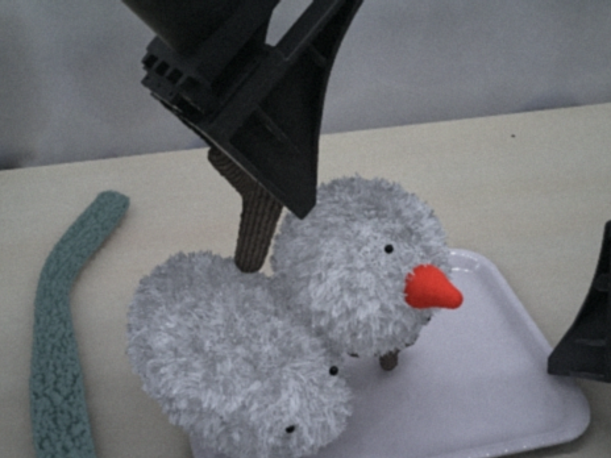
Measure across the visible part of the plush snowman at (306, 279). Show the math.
Actual size: about 17.6 cm
Endpoints: (214, 452), (362, 176)
Size in the image = sqrt((362 - 214)^2 + (452 - 176)^2) = 313 px
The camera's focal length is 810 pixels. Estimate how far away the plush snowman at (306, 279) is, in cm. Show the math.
Depth = focal length * actual size / size in the image = 810 * 17.6 / 313 = 45.5 cm
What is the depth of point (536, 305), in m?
0.630
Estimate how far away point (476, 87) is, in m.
0.876
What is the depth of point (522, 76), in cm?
88.3
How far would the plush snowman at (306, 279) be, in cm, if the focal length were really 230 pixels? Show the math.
Depth = focal length * actual size / size in the image = 230 * 17.6 / 313 = 12.9 cm
